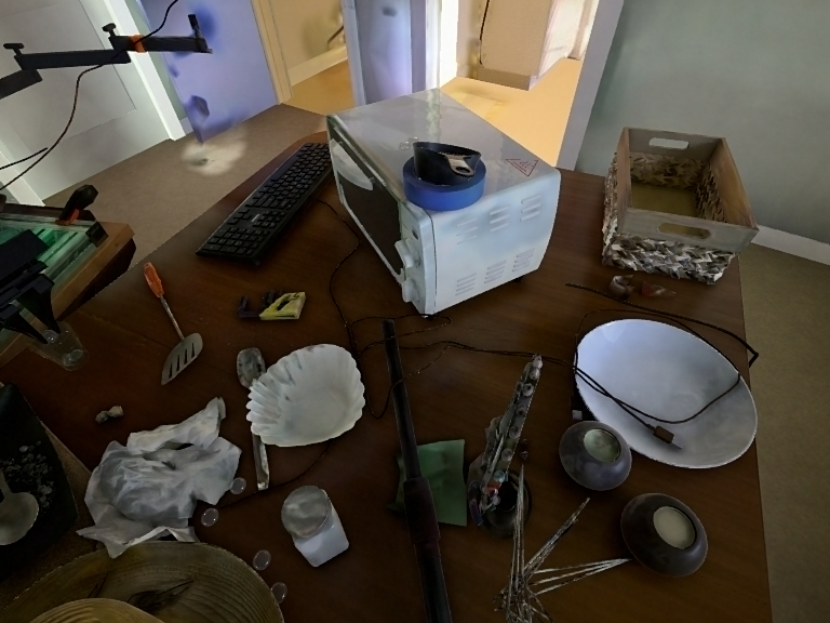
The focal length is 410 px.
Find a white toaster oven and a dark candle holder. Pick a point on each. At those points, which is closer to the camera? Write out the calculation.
White toaster oven: pixel (470, 246), depth ≈ 56.2 cm
Dark candle holder: pixel (651, 541), depth ≈ 40.2 cm
Compare the depths: 40.2 < 56.2
Answer: dark candle holder
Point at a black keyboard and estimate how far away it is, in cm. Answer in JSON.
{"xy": [277, 215], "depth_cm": 81.9}
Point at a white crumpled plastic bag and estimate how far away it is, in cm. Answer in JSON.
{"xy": [151, 500], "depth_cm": 46.4}
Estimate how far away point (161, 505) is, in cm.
46.5
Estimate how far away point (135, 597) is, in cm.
40.0
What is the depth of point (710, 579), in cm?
42.5
